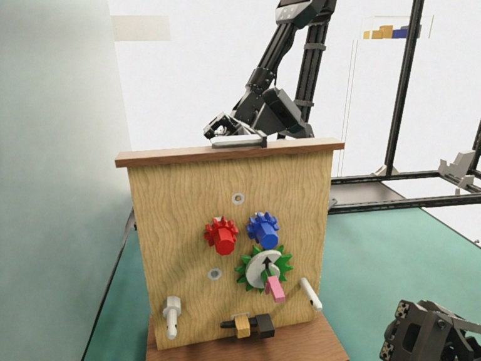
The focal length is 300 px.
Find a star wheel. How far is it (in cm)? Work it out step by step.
Pixel: (260, 267)
Endpoints: (234, 270), (293, 269)
Apparent size = √((293 - 234)² + (270 - 269)²) = 59 px
Real size ≈ 7.1 cm
Depth = focal length × real size / apparent size = 300 × 7.1 / 59 = 36.1 cm
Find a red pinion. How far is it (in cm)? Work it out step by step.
Pixel: (226, 244)
Endpoints: (205, 231), (236, 238)
Apparent size = √((236 - 205)² + (238 - 231)²) = 32 px
Real size ≈ 3.2 cm
Depth = focal length × real size / apparent size = 300 × 3.2 / 32 = 30.0 cm
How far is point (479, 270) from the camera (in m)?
0.519
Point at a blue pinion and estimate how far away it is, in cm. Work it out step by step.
Pixel: (264, 230)
Endpoints: (256, 242), (272, 216)
Apparent size = √((272 - 256)² + (242 - 216)²) = 31 px
Real size ≈ 3.2 cm
Depth = focal length × real size / apparent size = 300 × 3.2 / 31 = 31.0 cm
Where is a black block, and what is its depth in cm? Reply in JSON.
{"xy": [264, 323], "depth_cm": 36.4}
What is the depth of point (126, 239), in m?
0.623
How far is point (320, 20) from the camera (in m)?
0.589
